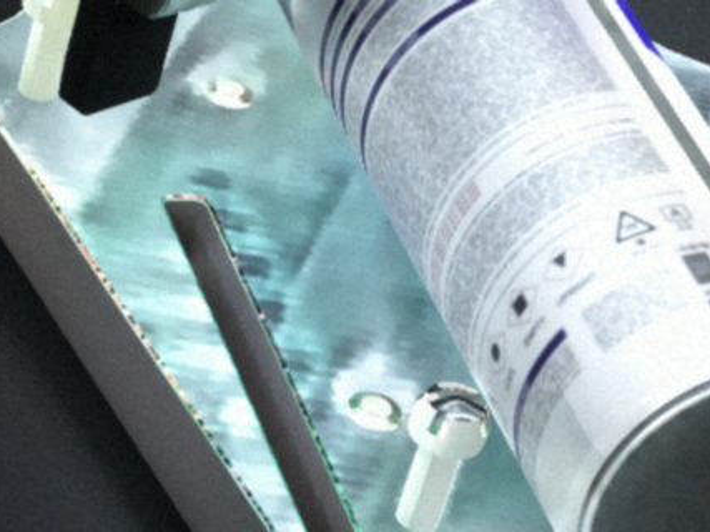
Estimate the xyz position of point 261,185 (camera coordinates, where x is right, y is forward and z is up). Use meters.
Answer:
(-0.018, 0.670, 0.016)

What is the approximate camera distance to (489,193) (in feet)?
1.979

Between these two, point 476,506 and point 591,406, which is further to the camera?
point 476,506

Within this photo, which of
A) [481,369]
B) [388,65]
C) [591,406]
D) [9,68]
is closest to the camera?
[591,406]

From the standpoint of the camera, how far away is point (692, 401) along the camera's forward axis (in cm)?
55.3

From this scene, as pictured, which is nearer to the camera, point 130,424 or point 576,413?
point 576,413

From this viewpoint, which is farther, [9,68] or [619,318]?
[9,68]

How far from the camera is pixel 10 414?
626 mm

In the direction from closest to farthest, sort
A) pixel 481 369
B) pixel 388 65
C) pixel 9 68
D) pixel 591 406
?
pixel 591 406 < pixel 481 369 < pixel 388 65 < pixel 9 68

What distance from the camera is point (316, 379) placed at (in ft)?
2.045

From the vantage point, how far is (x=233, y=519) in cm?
59.7

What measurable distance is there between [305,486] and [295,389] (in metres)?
0.018

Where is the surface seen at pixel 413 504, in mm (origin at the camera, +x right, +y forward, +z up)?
(10, 592, -42)

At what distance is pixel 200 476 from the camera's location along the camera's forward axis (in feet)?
1.989

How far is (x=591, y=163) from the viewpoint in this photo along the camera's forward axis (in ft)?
1.955

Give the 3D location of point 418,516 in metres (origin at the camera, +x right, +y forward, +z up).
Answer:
(0.011, 0.593, -0.044)

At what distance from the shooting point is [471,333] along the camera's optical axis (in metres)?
0.602

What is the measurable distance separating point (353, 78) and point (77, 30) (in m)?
0.054

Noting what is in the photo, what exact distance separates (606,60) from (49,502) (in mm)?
129

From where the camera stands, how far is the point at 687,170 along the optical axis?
0.597m

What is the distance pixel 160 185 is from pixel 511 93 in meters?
0.083

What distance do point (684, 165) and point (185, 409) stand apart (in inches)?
3.89
